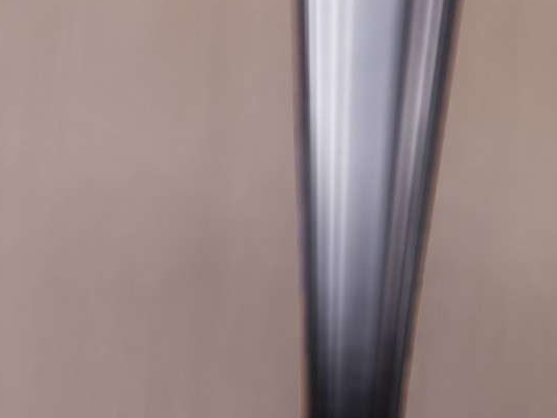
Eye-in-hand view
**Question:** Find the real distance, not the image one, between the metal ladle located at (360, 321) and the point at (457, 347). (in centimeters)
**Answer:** 10.8 cm

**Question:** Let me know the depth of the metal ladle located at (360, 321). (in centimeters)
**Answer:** 9.7 cm

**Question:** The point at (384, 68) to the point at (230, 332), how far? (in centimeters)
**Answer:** 12.1 cm

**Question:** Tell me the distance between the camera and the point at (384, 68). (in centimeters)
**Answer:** 9.5 cm

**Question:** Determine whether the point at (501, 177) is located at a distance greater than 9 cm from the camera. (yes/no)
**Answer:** yes

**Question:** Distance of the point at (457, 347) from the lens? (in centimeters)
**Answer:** 20.2 cm

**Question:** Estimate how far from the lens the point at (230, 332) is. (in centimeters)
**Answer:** 21.0 cm

